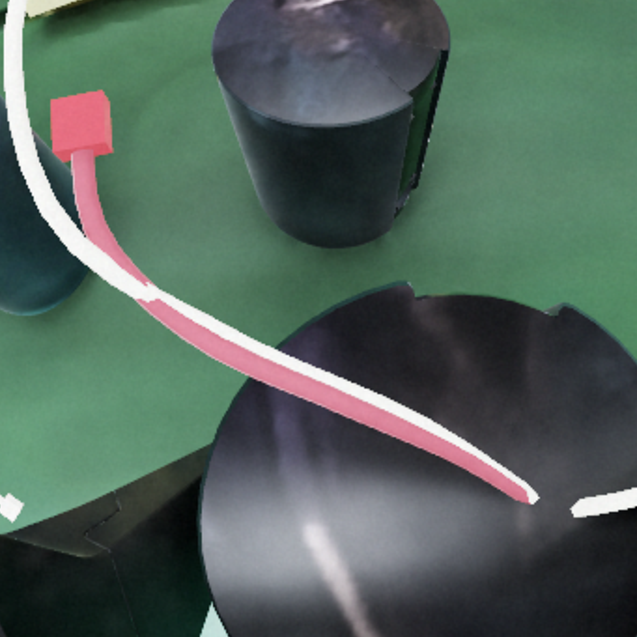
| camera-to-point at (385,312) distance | 0.073 m |
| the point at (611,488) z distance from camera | 0.067 m |
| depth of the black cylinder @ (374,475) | 0.069 m |
